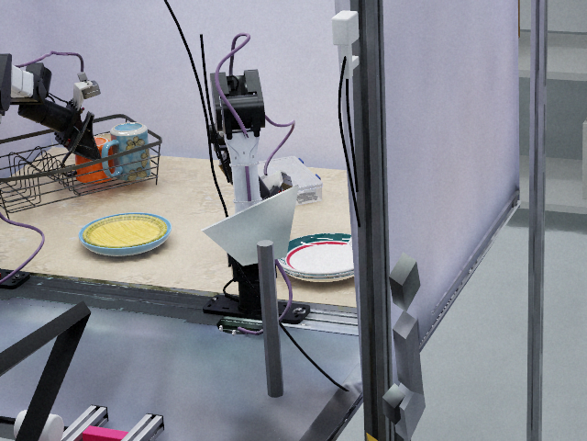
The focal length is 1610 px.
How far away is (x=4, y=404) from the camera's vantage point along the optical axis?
2762mm

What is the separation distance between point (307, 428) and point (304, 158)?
127.7cm

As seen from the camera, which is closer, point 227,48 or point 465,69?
point 465,69

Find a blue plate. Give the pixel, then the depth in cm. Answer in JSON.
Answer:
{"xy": [146, 247], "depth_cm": 332.0}

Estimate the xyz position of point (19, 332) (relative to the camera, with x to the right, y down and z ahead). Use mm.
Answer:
(-514, 209, 3025)

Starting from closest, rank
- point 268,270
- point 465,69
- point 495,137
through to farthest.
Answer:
point 268,270
point 465,69
point 495,137

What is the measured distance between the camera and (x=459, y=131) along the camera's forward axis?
3.151m

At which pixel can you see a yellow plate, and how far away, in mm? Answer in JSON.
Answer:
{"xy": [112, 231], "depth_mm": 3431}

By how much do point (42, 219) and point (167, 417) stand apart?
39.52 inches

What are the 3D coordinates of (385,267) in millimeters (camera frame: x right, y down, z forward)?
(149, 76, 2607)

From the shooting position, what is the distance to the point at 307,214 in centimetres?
350.0

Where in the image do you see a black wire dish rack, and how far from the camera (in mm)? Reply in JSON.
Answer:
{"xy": [53, 171], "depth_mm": 3534}

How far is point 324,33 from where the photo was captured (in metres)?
3.665

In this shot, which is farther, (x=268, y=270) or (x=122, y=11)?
(x=122, y=11)

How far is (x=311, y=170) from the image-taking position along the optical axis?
3.752 meters

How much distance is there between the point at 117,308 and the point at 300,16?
925mm

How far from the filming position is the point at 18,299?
3.161 metres

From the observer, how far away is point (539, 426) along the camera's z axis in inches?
150.28

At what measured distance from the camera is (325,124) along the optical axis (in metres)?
3.751

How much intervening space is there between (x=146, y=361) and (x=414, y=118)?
646mm
